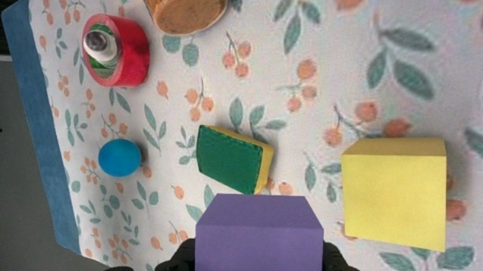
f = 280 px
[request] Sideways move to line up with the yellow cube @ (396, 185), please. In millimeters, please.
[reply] Right: 100 mm.
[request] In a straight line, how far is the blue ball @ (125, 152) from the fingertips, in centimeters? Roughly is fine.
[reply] 36 cm.
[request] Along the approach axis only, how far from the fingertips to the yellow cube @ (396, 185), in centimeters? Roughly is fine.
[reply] 6 cm.
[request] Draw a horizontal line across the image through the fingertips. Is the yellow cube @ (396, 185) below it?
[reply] No.
